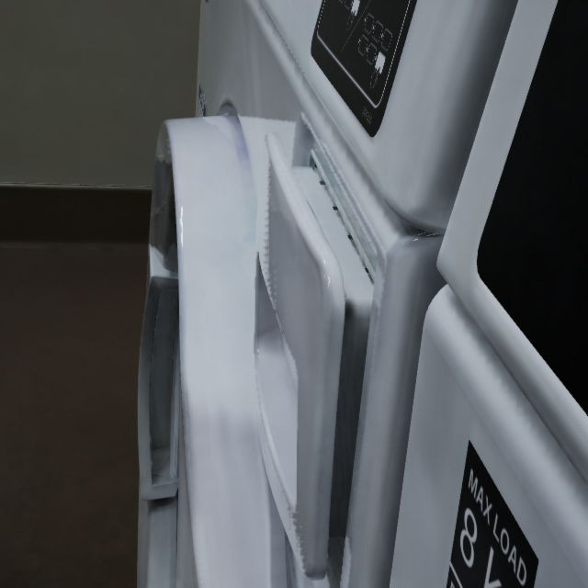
Relative to the camera, point (207, 195) sits at a depth of 0.5m.
Of point (350, 479) and point (124, 579), the shallower in depth is point (350, 479).
The estimated depth of point (310, 192) from the camera is 0.4m.
Straight-line distance, point (350, 479) to point (66, 412): 1.7m.
